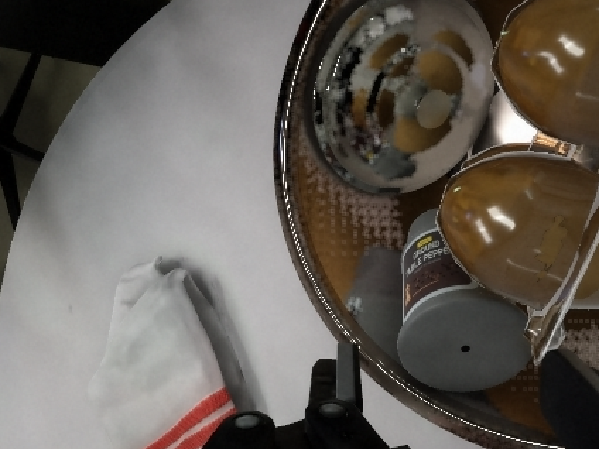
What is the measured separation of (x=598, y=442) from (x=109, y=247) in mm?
379

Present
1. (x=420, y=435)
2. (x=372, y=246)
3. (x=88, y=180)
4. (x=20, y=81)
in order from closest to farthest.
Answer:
(x=372, y=246) → (x=420, y=435) → (x=88, y=180) → (x=20, y=81)

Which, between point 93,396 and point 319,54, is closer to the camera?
point 319,54

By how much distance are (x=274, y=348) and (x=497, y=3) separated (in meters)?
0.226

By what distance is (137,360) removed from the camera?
1.155 feet

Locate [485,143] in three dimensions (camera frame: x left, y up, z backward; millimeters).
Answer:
(-86, 38, -235)

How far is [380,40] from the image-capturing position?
194 mm

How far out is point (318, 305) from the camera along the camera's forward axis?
8.05 inches

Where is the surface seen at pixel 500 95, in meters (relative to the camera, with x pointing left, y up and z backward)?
(-0.091, 0.058, -0.230)

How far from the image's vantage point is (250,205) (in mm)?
326

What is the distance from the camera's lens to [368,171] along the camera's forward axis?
0.714ft

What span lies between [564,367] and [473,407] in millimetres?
47

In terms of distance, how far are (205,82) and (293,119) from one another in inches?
6.15

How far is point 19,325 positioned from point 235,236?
32.0 centimetres

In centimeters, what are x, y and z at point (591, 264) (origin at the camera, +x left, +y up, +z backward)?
(-7.6, -1.0, -12.9)

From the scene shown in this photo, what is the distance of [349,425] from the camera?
10.5cm

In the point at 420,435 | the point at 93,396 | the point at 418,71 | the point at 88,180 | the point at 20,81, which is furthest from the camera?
the point at 20,81

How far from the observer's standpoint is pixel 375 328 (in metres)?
0.201

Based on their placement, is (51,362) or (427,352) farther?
(51,362)

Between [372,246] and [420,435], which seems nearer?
[372,246]

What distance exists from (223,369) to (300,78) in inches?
8.46

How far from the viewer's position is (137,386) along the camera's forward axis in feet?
1.193

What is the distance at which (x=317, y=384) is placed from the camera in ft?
0.439
